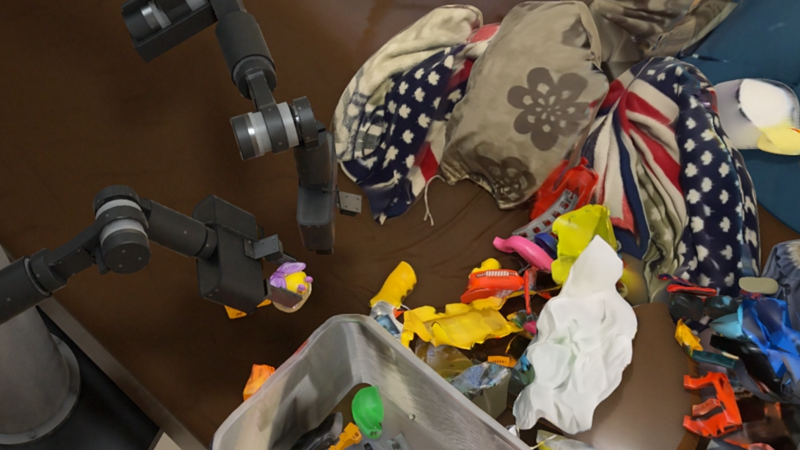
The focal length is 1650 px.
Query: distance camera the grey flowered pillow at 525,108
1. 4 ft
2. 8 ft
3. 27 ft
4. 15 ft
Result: 2. 8 ft
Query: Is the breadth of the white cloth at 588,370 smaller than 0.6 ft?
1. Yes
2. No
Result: 1. Yes
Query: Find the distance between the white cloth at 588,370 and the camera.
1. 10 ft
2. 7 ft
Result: 2. 7 ft
